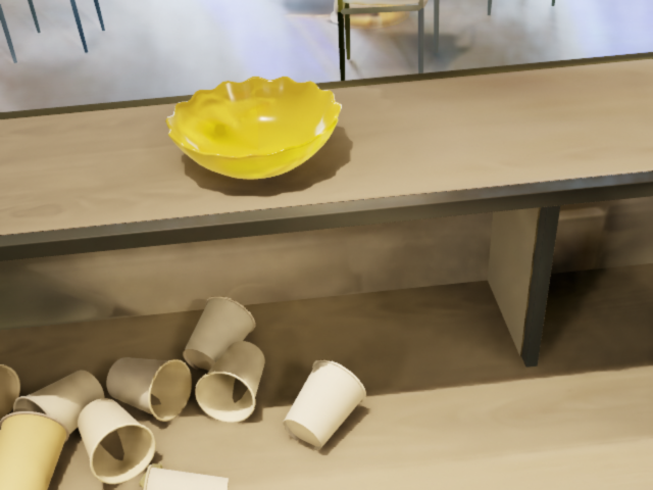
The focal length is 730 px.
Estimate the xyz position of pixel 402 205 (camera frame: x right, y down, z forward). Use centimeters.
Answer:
(7.6, -3.9, 73.6)

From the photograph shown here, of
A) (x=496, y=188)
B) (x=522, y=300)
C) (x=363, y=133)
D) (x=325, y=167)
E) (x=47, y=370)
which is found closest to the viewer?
(x=496, y=188)

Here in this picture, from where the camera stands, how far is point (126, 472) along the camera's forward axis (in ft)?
2.787

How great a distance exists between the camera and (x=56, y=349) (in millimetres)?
1030

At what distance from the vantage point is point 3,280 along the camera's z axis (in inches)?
40.22

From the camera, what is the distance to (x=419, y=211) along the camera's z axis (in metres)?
0.741

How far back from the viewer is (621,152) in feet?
2.601

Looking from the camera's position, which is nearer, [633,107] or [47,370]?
[633,107]

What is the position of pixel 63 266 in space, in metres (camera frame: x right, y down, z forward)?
(-0.364, 0.030, 1.017)

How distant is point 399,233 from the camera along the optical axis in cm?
103.2

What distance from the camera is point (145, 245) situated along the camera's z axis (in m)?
0.736

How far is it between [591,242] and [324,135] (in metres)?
0.504

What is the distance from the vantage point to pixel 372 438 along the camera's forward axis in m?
0.869

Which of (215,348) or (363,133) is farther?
(215,348)

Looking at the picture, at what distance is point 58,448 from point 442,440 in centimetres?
44.4

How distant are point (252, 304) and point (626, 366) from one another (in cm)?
51.8

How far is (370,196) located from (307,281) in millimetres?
339

